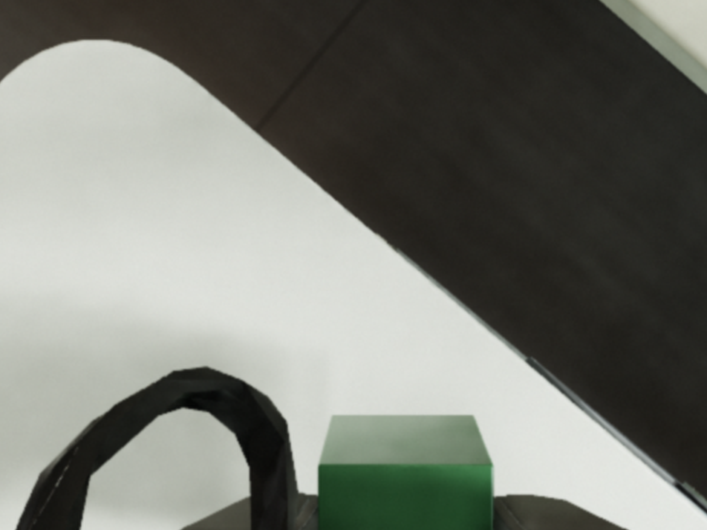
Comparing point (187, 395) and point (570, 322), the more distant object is point (570, 322).
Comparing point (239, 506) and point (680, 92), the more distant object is point (680, 92).
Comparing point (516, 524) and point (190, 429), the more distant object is point (190, 429).
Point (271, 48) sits 77 centimeters from the camera.
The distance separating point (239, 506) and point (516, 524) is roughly 4 centimeters.
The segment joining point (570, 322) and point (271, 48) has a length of 30 centimeters.
